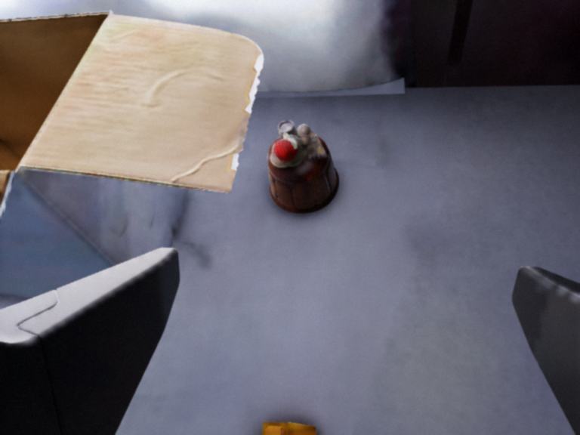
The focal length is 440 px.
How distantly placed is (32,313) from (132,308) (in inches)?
0.82

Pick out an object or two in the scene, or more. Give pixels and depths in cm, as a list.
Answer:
- chocolate cake (304,171): 34.6 cm

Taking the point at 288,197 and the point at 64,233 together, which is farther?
the point at 288,197

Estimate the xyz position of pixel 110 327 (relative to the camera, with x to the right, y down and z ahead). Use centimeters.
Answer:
(-3.3, 2.0, 8.2)

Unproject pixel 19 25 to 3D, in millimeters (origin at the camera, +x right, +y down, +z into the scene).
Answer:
(-190, -135, 309)

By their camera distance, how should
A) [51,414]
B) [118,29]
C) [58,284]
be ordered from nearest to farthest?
[51,414], [118,29], [58,284]

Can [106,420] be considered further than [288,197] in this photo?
No

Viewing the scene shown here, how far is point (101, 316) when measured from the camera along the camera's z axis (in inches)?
3.09

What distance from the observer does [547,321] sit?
9.6cm

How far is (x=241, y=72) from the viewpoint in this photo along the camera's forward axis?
26.7 centimetres

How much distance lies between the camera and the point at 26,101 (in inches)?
14.71

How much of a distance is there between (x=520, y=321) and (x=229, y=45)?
0.778ft

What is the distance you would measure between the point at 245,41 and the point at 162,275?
0.22m

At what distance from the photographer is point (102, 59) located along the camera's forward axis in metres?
0.26

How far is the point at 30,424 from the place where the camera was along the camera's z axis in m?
0.06

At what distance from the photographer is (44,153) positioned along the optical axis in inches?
8.77

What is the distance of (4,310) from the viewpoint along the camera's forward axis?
0.234 feet
